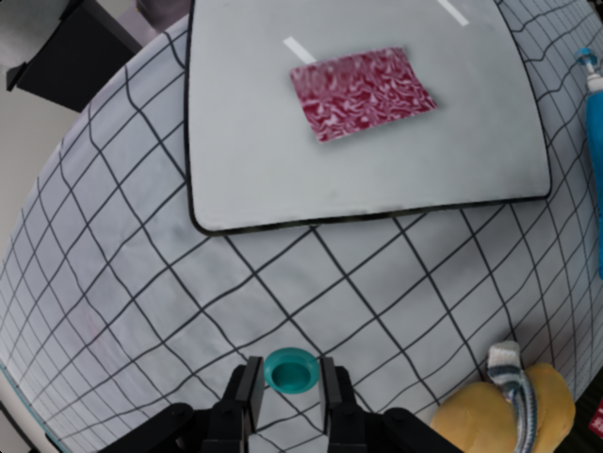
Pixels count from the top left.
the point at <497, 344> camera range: 15.8 centimetres
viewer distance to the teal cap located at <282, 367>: 11.7 centimetres
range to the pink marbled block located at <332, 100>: 15.0 centimetres
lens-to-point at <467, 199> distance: 15.5 centimetres
